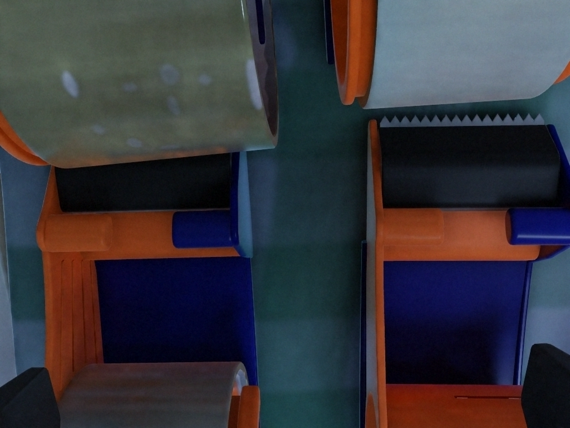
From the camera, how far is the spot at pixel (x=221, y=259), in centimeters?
21.6 cm
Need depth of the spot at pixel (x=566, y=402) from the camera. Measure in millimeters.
97 mm
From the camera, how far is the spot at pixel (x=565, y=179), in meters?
0.180 m
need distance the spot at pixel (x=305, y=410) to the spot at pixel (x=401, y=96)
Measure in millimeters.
146 mm
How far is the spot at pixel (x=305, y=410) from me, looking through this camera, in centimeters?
24.3 cm
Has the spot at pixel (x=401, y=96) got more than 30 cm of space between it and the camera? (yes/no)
no
